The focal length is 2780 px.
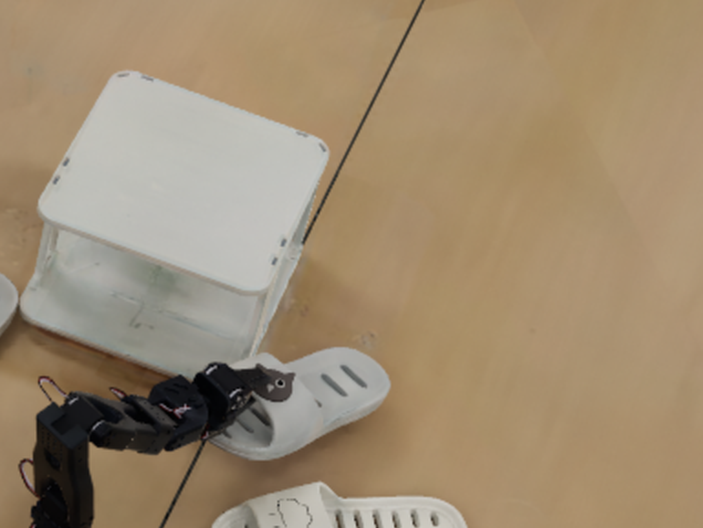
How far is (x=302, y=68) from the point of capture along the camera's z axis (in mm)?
3260

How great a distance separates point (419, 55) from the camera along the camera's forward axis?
10.903 ft

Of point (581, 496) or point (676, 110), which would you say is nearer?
point (581, 496)

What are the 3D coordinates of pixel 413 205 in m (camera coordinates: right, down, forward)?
(0.070, -0.066, 3.139)

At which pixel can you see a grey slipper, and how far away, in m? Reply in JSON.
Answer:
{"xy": [314, 391], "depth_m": 2.831}

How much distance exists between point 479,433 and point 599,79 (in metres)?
0.62

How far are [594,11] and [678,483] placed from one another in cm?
75.7

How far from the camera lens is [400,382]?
2944 mm

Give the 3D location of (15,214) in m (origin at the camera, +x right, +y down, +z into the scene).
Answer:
(-0.362, -0.053, 2.991)

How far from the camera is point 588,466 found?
292.0cm

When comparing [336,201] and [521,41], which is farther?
[521,41]

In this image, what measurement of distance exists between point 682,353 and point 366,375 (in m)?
0.39

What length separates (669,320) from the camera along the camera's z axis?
122.08 inches

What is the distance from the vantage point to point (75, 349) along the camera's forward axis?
2875 mm

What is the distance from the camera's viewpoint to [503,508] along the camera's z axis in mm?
2853

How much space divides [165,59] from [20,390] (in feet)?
1.82

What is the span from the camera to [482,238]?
312.7cm

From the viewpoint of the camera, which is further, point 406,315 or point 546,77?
point 546,77
